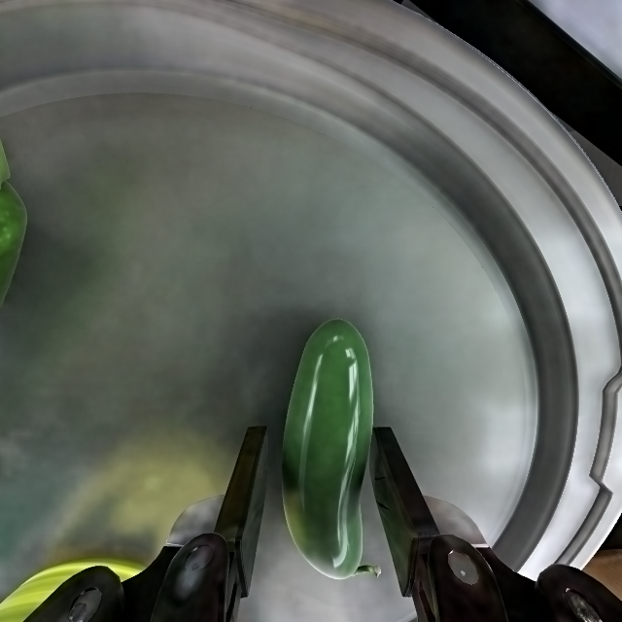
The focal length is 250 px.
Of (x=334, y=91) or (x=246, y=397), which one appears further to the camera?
(x=246, y=397)

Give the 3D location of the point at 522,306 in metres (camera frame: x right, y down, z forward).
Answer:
(0.076, -0.002, 0.088)

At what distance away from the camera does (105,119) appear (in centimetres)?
7.3

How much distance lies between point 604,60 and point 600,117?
18 mm

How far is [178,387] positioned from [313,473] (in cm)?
6.1

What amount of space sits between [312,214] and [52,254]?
8.9 cm

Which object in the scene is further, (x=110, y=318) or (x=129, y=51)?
(x=110, y=318)

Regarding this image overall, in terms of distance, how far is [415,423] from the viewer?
0.101 m

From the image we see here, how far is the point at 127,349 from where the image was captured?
0.303 feet

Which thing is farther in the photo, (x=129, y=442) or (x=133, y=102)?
(x=129, y=442)

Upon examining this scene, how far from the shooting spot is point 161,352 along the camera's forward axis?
0.093 metres

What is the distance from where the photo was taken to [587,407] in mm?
91

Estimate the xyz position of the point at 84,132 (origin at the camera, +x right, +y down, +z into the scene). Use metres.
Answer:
(-0.068, -0.054, 0.074)

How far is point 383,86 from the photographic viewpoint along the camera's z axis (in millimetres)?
65

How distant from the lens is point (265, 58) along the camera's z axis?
66mm

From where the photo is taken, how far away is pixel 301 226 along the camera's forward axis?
81mm

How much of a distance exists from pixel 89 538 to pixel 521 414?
20.4 cm

